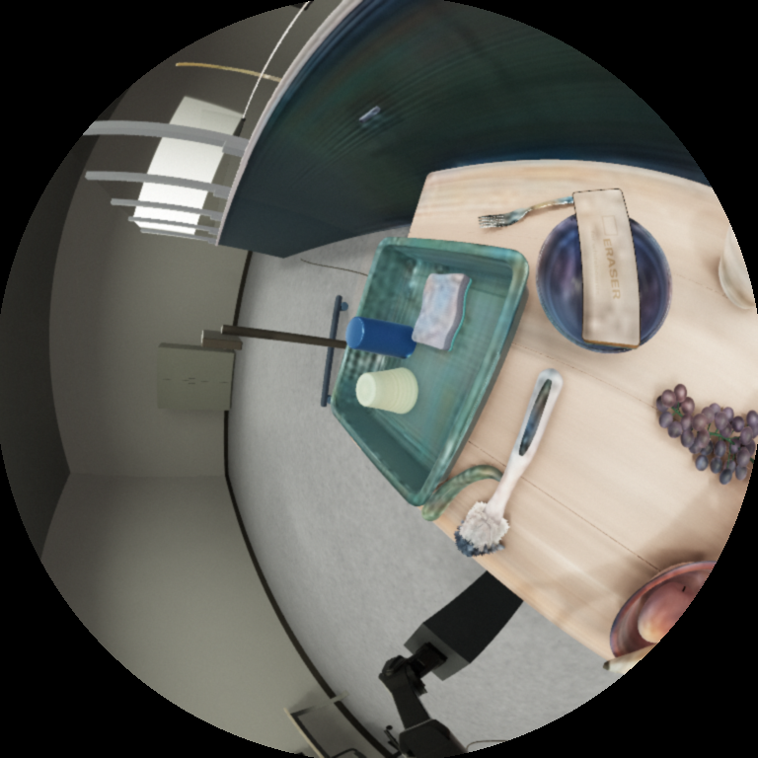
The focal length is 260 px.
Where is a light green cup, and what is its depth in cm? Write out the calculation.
Position in the image: (402, 398)
Opposite edges: (356, 390), (418, 390)
Span in the image = 418 - 356 = 62 px
True span ≈ 9.9 cm
Distance = focal length * true span / span in the image = 260 * 9.9 / 62 = 41.5 cm
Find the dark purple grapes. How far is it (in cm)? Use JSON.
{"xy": [672, 402], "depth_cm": 13.1}
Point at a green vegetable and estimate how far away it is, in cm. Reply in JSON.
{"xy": [453, 485], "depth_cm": 33.9}
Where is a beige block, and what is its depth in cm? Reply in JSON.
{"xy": [614, 273], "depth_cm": 14.3}
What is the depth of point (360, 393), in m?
0.414
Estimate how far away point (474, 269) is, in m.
0.338
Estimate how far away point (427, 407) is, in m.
0.407
